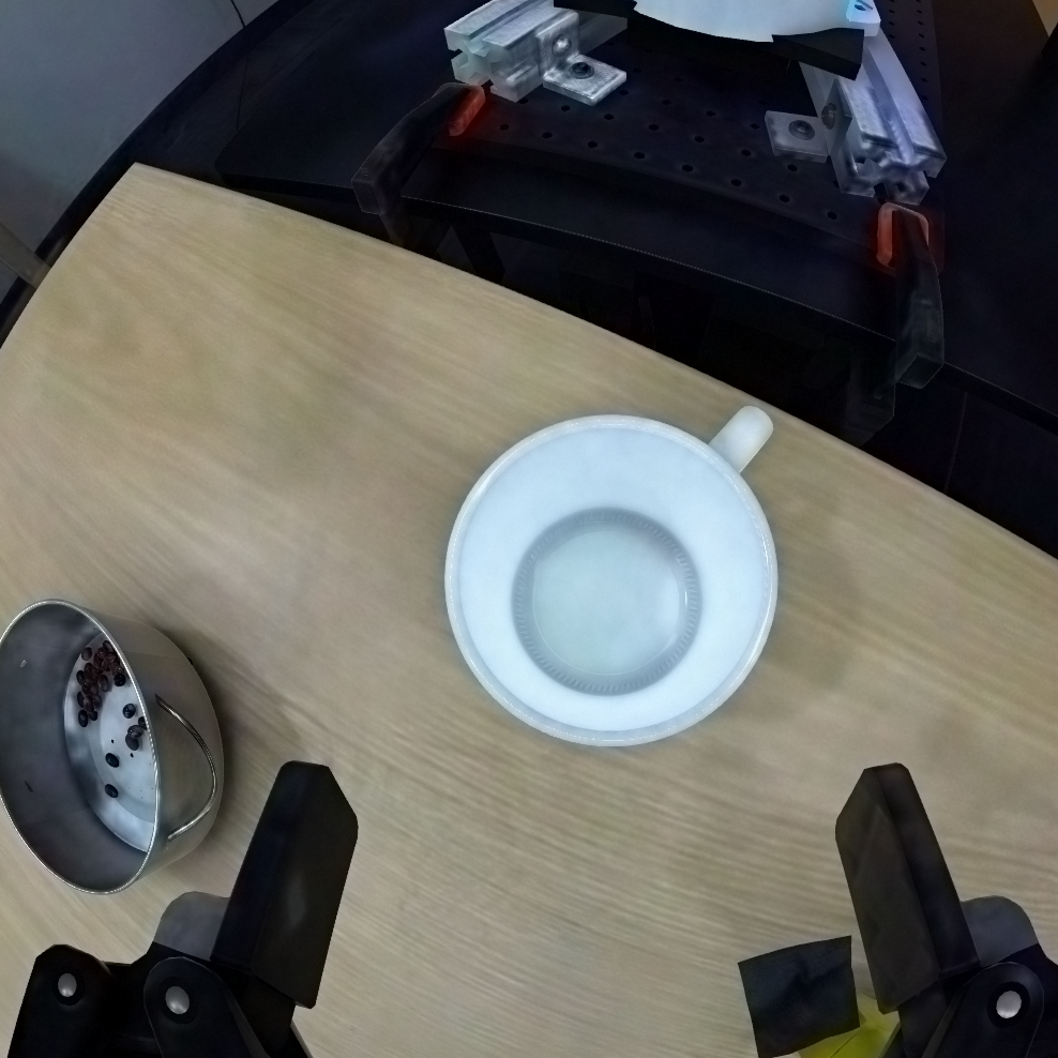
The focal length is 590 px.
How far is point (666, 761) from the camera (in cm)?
20.2
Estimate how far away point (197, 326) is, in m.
0.26
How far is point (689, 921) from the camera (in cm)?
18.2
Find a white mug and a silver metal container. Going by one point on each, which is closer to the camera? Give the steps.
White mug: at (619, 629), depth ≈ 21.2 cm
Silver metal container: at (170, 695), depth ≈ 17.2 cm
Depths: 17.2 < 21.2
Closer to the camera: silver metal container
